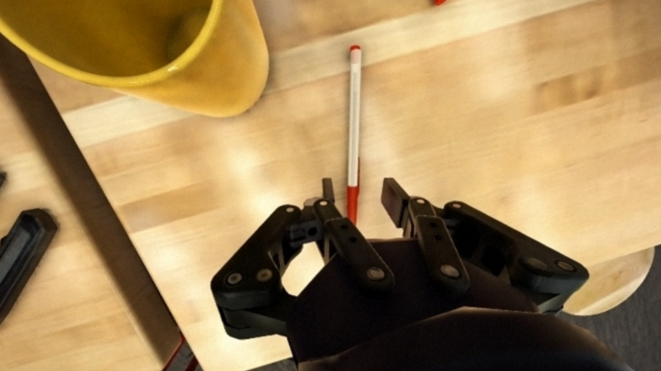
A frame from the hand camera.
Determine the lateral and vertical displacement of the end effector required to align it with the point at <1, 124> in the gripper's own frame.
left by 10.7 inches / up by 1.8 inches
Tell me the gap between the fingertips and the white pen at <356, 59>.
3.9 inches
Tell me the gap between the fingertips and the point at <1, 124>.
10.9 inches
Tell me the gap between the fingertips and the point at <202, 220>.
5.5 inches
